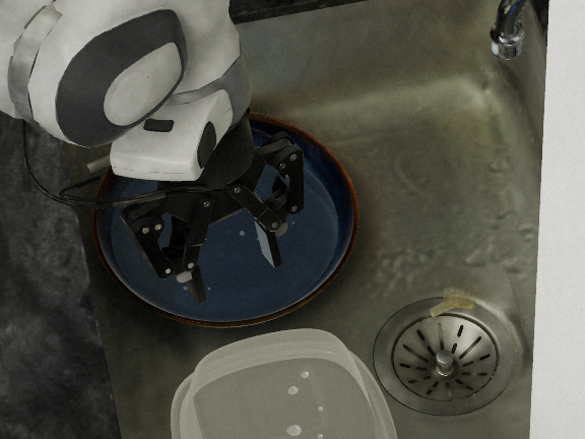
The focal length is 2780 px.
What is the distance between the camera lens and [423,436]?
2183mm

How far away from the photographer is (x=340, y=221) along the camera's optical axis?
228.6cm

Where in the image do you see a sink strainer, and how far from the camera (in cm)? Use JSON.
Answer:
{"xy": [461, 369], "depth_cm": 224.5}

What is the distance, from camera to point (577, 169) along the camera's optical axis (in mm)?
1191

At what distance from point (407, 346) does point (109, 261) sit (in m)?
0.25

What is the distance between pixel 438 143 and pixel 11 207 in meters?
0.40

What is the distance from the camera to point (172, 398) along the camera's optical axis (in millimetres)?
2211

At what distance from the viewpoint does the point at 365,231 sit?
2.31 metres

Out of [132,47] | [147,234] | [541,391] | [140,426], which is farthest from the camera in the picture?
[140,426]

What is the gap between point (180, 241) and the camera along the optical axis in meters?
2.08

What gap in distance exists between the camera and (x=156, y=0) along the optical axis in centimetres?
186.8

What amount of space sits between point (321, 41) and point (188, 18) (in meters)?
0.42

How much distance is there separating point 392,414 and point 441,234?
0.593 ft

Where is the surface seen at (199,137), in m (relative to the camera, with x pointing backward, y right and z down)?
(-1.928, -0.064, -0.057)

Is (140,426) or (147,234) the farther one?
(140,426)

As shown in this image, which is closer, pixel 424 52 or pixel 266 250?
pixel 266 250

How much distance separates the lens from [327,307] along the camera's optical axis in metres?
2.26

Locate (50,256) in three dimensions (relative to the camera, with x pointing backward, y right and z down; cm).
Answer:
(-211.8, -18.4, 2.8)
